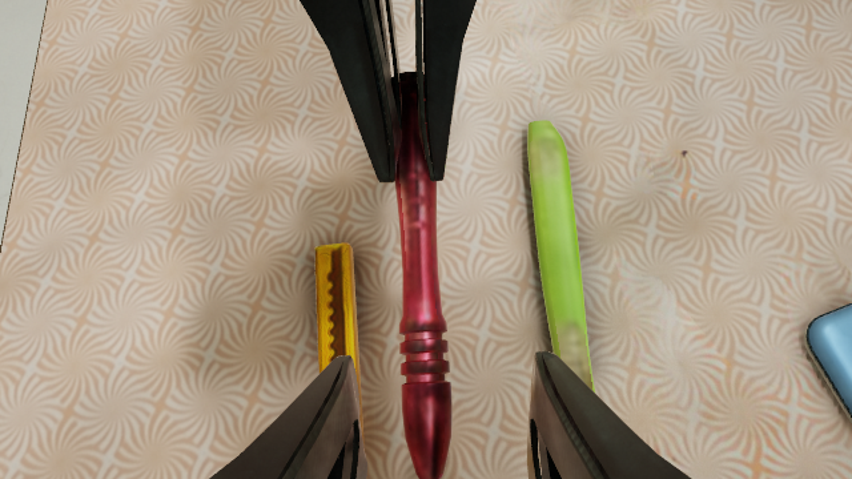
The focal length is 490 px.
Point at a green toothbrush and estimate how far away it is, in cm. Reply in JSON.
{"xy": [546, 178], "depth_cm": 18.7}
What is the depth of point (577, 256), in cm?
17.9
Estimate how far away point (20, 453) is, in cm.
18.0
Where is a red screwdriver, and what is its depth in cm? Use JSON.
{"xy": [416, 222], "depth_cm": 11.4}
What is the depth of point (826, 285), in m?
0.180
